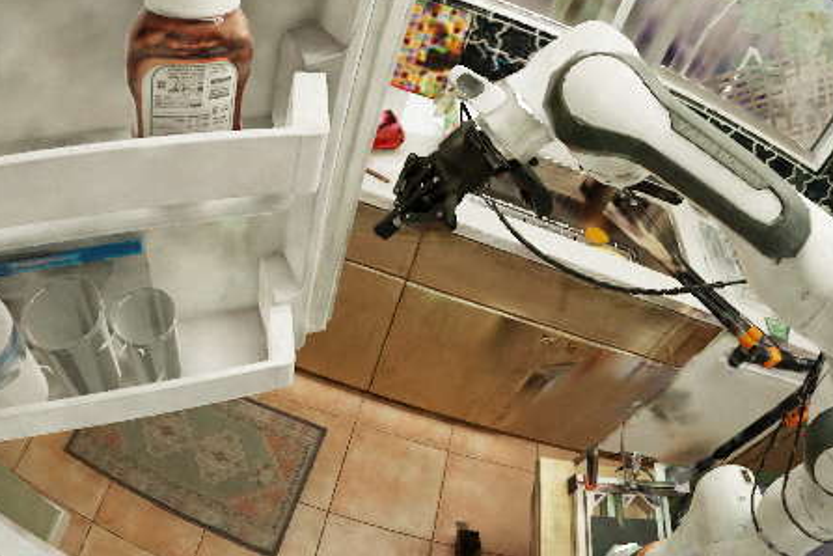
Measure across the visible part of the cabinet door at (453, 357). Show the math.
Real span: about 45.4 cm
Edge pixels: (388, 336), (525, 381)
Apparent span = sqrt((525 - 388)^2 + (381 - 336)^2) = 144 px
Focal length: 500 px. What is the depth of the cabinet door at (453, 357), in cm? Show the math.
Distance from the camera = focal length * real span / apparent span = 500 * 45.4 / 144 = 157.6 cm
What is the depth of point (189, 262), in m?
0.438
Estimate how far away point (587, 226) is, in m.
1.728
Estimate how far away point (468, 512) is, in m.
1.559
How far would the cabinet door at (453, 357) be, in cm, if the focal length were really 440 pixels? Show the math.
Distance from the camera = focal length * real span / apparent span = 440 * 45.4 / 144 = 138.7 cm
